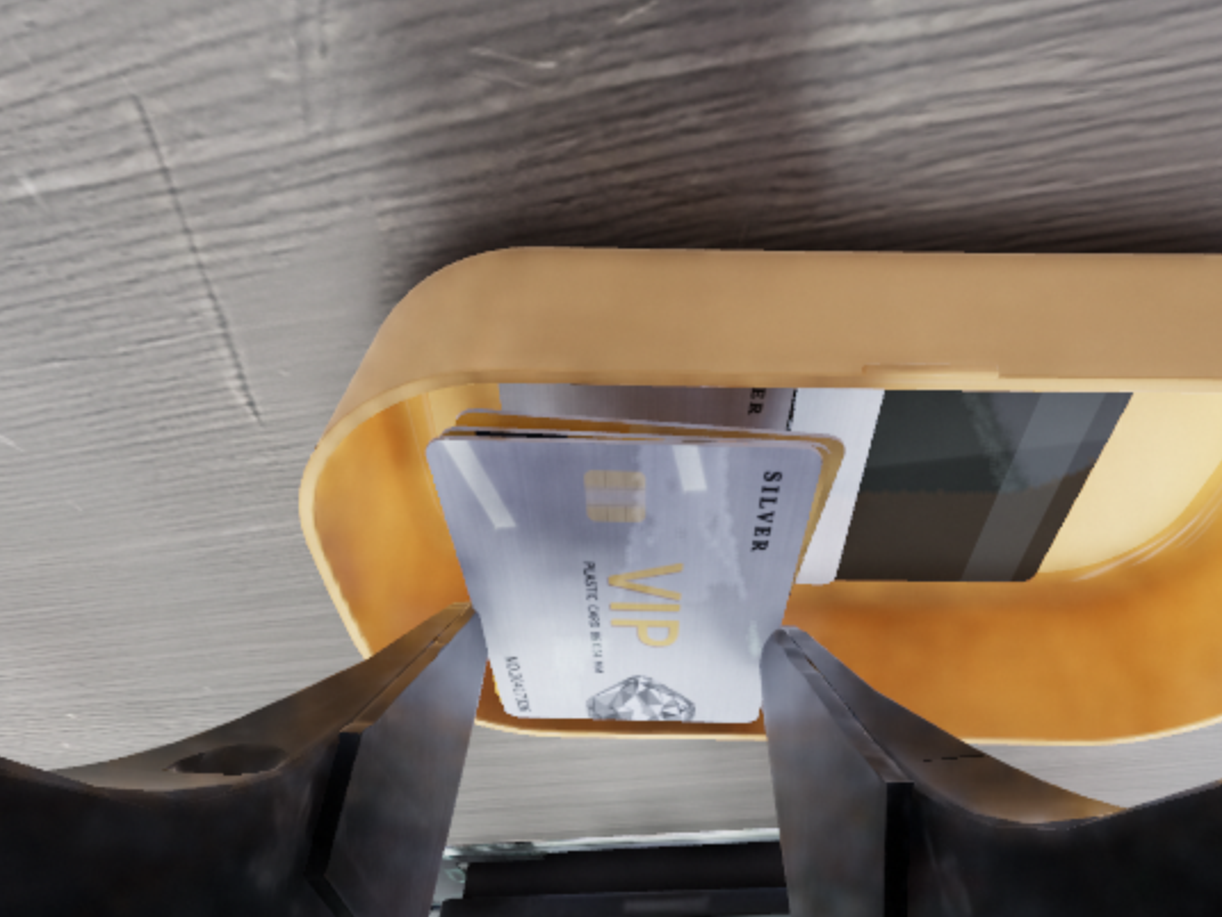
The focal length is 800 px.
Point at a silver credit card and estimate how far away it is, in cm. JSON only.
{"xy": [612, 553], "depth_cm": 12.5}
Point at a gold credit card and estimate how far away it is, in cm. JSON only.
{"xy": [502, 418], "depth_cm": 10.7}
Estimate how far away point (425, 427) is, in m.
0.166
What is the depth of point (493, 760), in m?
0.285
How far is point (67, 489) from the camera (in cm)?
18.8
